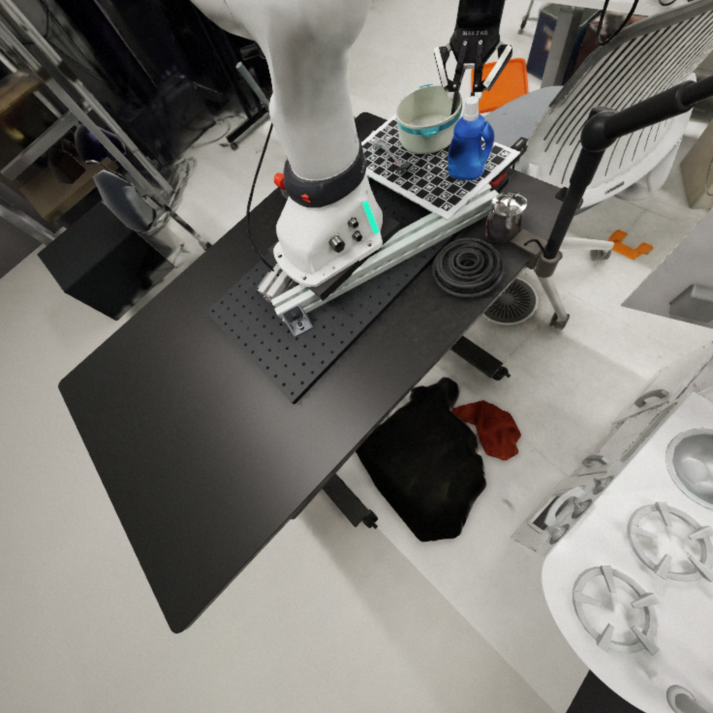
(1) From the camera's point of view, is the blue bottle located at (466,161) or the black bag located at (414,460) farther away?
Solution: the black bag
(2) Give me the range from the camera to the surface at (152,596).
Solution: ~1.245 m
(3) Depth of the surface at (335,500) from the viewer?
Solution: ~1.136 m
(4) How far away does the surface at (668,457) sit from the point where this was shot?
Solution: ~0.665 m
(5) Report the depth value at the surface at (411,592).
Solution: ~1.057 m
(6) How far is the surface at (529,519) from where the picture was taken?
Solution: ~0.961 m
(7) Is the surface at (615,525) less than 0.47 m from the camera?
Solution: no
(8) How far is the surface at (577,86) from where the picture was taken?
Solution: ~0.592 m
